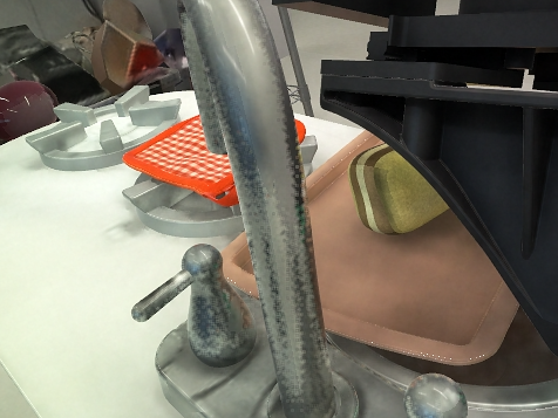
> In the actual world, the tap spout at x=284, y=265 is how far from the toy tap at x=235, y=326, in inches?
about 2.8in
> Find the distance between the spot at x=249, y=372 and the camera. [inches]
about 8.0in
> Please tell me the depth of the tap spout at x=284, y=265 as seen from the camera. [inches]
about 5.5in
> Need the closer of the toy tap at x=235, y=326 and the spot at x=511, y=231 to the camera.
the spot at x=511, y=231
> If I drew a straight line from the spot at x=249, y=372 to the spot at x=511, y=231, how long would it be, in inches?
about 4.5in
